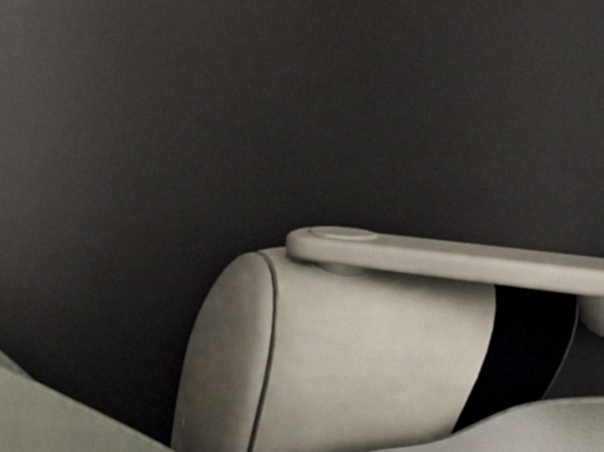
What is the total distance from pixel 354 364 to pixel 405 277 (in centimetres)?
3.3

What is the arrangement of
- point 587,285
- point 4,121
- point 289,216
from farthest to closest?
1. point 289,216
2. point 4,121
3. point 587,285

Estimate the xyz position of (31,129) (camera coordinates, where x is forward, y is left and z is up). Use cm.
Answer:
(20.7, 8.4, 3.0)

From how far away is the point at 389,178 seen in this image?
0.25 metres

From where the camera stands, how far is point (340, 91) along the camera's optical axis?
0.778 ft

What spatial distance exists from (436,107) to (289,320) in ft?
0.39

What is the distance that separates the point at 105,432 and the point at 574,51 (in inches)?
8.79

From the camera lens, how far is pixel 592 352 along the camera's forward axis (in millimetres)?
290

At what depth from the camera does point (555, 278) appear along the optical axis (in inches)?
6.35

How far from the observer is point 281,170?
0.23 m

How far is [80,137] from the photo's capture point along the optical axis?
0.696 ft

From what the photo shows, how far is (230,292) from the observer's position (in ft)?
0.61

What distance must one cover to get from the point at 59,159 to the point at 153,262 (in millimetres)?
45

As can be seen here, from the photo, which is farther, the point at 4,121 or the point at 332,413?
the point at 4,121

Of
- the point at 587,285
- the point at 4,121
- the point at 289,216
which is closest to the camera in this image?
the point at 587,285

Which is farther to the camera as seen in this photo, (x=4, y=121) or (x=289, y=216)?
(x=289, y=216)

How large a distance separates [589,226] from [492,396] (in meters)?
0.13

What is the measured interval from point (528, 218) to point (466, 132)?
0.05 metres

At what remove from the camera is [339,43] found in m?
0.23

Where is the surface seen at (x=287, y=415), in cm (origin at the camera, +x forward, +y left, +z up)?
(16.2, 0.4, -4.7)

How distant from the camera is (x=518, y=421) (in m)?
0.17

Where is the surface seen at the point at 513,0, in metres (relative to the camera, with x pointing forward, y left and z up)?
(0.253, -0.078, 0.083)
